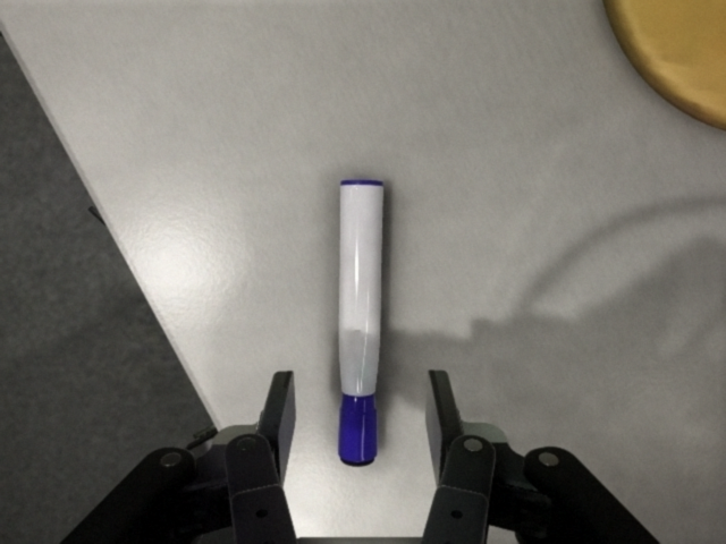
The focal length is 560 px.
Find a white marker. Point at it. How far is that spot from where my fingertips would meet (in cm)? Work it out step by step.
Where the fingertips would meet: at (361, 392), depth ≈ 19.7 cm
White marker: at (364, 196), depth ≈ 23.9 cm
Ahead = object depth - fingertip depth = 23.9 - 19.7 = 4.2 cm
Right of the fingertips ≈ 0.1 cm
Down from the fingertips ≈ -7.5 cm
Distance = √(ahead² + right² + down²) = √(4.2² + 0.1² + (-7.5)²) = 8.6 cm
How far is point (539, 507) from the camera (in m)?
0.142
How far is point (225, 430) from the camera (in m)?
0.163
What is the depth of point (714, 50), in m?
0.238
